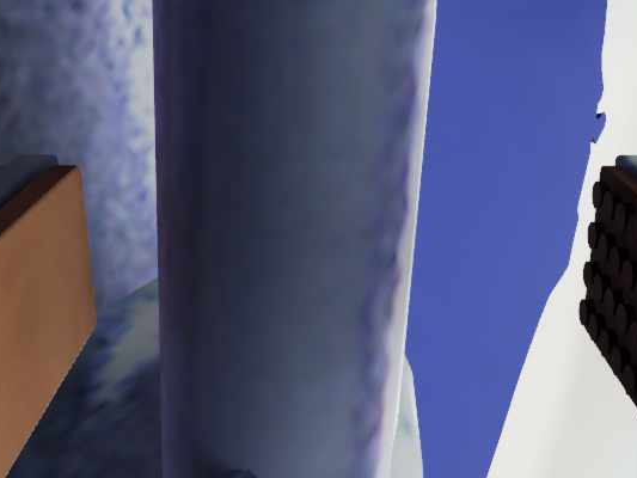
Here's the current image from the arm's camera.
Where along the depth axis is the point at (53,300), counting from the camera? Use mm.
85 mm
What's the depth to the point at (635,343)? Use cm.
8.1 cm
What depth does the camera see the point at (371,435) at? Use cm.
10.2 cm
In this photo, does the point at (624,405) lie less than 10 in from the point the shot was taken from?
no
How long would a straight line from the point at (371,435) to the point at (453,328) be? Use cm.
24.8 cm
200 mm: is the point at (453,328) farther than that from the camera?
yes
